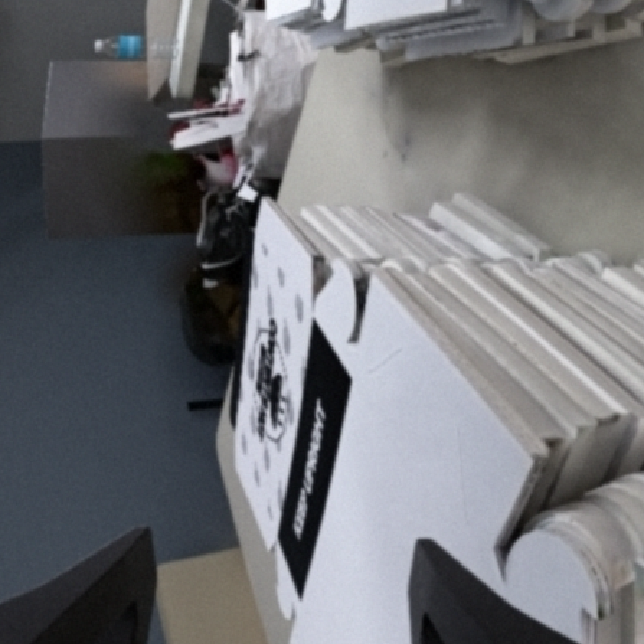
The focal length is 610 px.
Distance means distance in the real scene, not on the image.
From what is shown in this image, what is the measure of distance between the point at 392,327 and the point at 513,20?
0.160 m

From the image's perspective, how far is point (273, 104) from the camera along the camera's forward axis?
1.172m

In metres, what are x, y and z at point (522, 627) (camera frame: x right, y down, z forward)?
(0.025, 0.039, 0.068)

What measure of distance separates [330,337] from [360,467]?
5.9cm

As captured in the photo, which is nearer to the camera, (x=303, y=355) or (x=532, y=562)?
(x=532, y=562)

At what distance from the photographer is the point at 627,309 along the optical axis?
8.45 inches

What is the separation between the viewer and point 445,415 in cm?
17.8

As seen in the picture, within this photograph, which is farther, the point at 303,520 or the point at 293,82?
the point at 293,82

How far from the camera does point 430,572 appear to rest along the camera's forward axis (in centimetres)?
9.3

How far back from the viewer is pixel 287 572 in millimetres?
348

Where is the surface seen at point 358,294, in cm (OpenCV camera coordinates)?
(1.4, -1.1, 23.8)

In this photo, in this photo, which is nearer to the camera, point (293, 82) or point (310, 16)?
point (310, 16)

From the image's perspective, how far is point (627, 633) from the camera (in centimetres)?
12.9

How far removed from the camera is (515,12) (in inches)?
9.66

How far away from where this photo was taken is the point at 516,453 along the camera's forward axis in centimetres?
14.5

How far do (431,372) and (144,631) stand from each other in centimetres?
11.7

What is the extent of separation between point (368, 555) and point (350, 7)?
0.291m
